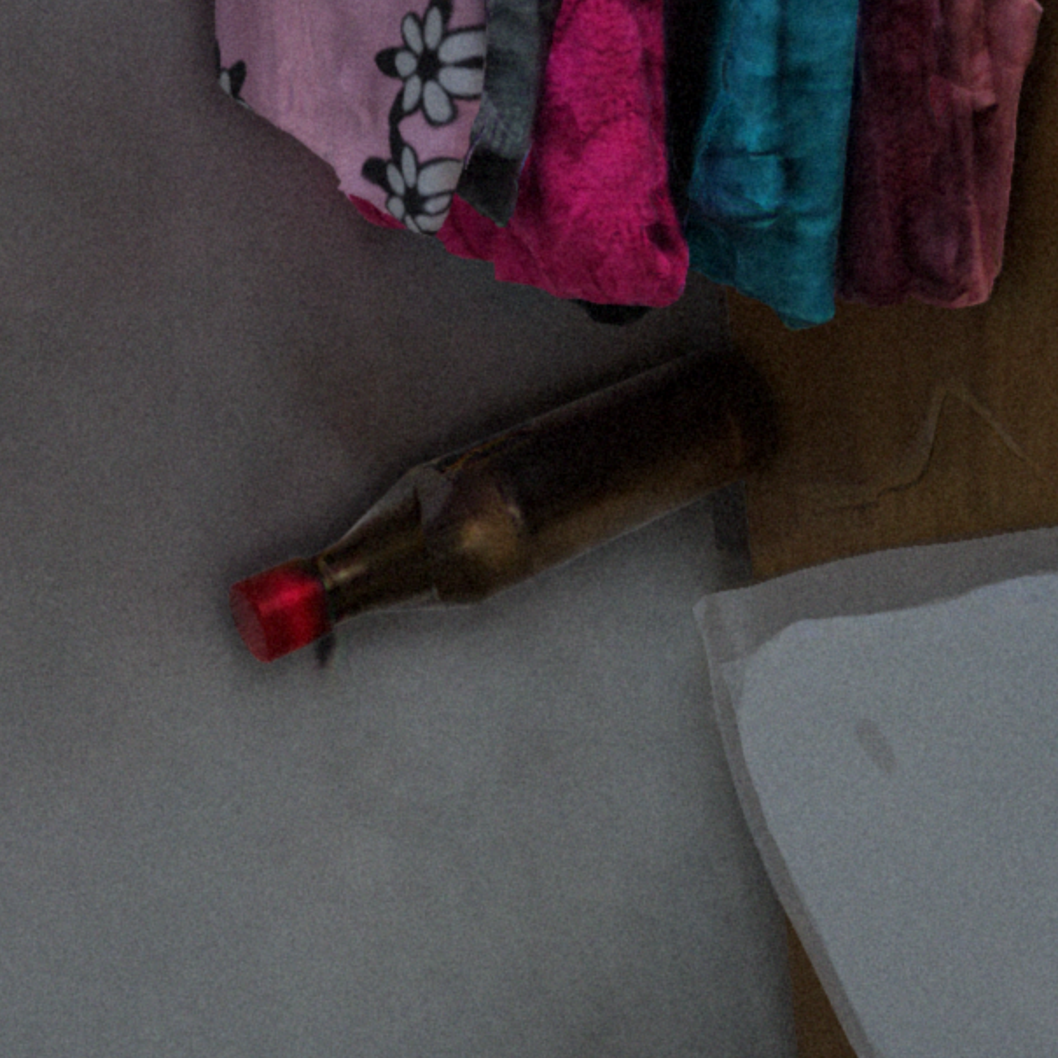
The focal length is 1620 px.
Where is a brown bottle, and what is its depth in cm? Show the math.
Location: (639, 459)
Edge pixels: (510, 427), (570, 559)
Apparent size = √((570 − 510)² + (559 − 427)²) = 145 px
Physical size ≈ 5.6 cm
Distance = focal length × physical size ÷ apparent size = 1620 × 5.6 ÷ 145 = 62.6 cm
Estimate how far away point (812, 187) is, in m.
0.480
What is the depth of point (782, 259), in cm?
49.1
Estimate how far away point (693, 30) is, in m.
0.462
